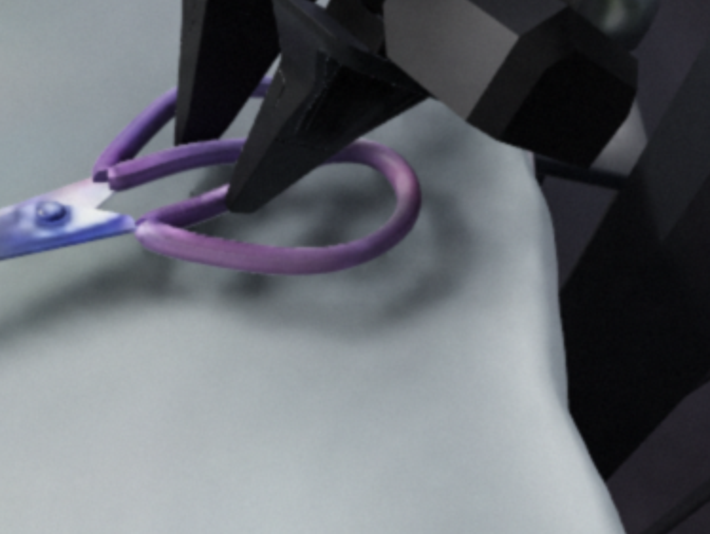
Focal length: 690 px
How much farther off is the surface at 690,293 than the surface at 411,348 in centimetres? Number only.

45.9

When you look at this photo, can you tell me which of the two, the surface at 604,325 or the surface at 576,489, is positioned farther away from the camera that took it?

surface at 604,325

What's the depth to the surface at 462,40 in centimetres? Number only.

14.4

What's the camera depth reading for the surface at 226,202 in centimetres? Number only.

22.7

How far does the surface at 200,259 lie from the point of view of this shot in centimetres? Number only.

21.1

